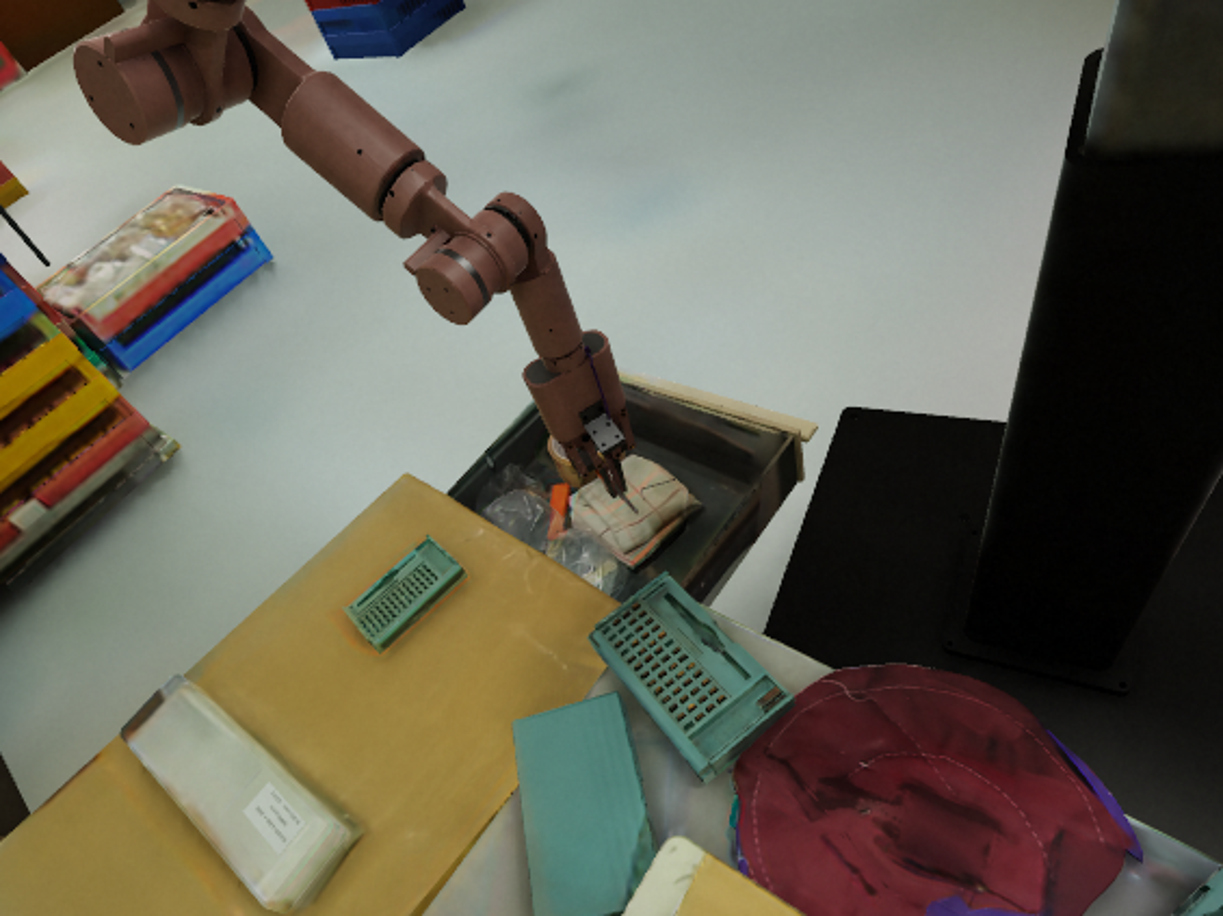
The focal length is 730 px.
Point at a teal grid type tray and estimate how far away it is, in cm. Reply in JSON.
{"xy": [719, 743], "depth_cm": 41.6}
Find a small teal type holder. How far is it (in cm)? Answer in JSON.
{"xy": [403, 605], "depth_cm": 74.4}
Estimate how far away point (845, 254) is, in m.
1.824
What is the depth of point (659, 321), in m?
1.903
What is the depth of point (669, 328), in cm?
187.2
